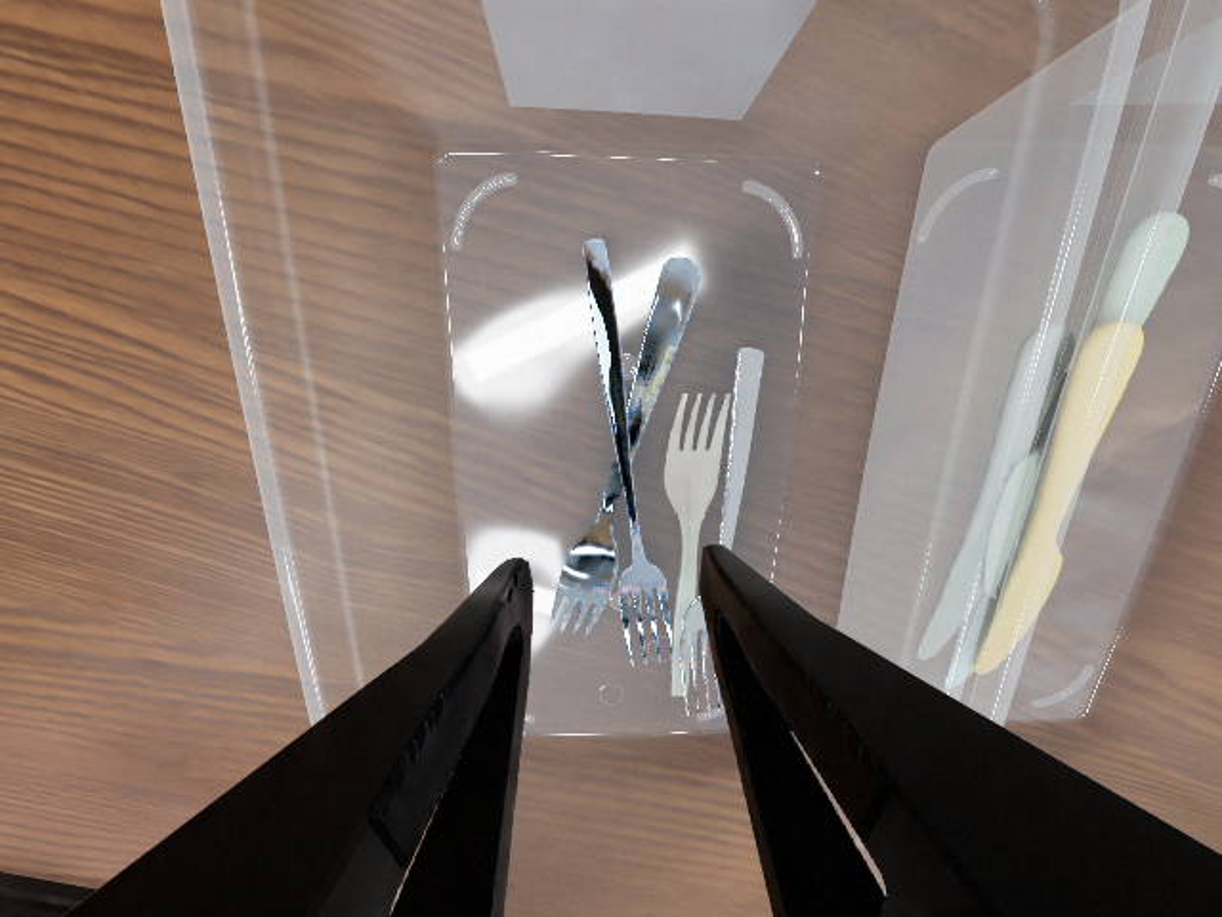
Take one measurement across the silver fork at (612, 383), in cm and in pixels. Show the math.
Real size ~ 16.1 cm
Edges: (592, 238), (641, 588)
Apparent size = sqrt((641 - 592)**2 + (588 - 238)**2) = 353 px
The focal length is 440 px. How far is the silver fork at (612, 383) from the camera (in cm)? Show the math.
Distance from the camera = focal length * real size / apparent size = 440 * 16.1 / 353 = 20.1 cm
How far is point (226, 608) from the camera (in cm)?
22.4
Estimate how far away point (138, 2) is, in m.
0.158
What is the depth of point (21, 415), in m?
0.196
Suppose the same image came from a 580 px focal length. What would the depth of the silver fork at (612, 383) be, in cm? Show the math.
Distance from the camera = focal length * real size / apparent size = 580 * 16.1 / 353 = 26.5 cm
